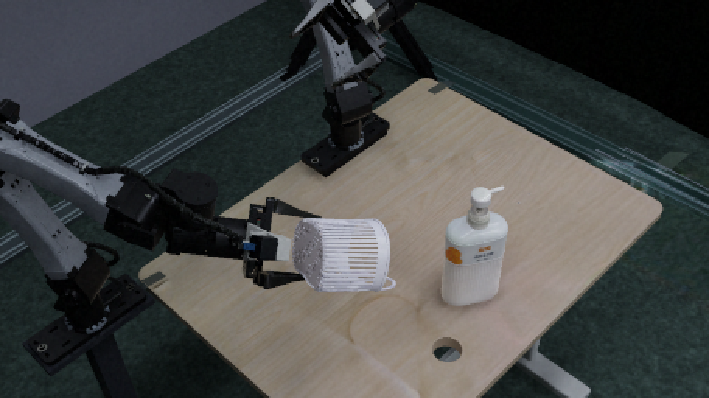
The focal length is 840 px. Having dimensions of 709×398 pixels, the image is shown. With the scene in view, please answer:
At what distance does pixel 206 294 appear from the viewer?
1.467 m

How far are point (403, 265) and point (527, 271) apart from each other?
22.0 cm

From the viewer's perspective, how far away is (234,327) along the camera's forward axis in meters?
1.416

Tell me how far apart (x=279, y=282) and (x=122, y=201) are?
0.787 ft

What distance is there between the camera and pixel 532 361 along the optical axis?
2.072 metres

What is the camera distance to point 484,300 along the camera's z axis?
1440mm

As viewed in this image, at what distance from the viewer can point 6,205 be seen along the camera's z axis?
47.41 inches

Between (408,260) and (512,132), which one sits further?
(512,132)

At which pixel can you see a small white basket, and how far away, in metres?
[313, 244], 1.141 metres

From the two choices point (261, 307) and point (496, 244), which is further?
point (261, 307)

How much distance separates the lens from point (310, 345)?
4.547 ft

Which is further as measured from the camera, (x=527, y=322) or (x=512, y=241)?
(x=512, y=241)

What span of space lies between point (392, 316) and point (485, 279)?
6.69 inches

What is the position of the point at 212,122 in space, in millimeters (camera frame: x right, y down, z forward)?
(-470, -254, 2772)

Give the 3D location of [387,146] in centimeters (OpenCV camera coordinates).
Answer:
(6.9, -10.7, 173.3)

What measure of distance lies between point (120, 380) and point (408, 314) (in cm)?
54.5

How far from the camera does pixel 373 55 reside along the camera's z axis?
4.037 ft

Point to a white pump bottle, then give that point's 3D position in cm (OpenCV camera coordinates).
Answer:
[482,260], at (20.7, 9.9, 135.7)

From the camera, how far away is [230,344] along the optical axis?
1.391m
